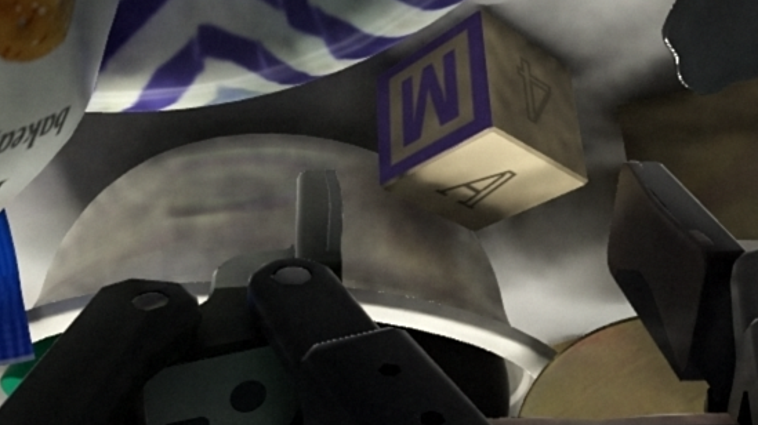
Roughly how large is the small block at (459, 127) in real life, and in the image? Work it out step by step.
Real size ≈ 4.6 cm
Edges: (378, 163), (571, 80)
Size in pixels = √((571 - 378)² + (163 - 80)²) = 210 px
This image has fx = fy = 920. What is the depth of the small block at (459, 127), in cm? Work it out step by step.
Depth = focal length × real size / size in pixels = 920 × 4.6 / 210 = 20.2 cm
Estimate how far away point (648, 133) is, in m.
0.209
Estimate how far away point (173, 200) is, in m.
0.203
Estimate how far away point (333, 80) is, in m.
0.211
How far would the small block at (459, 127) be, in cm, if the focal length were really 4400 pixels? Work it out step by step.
Depth = focal length × real size / size in pixels = 4400 × 4.6 / 210 = 96.4 cm
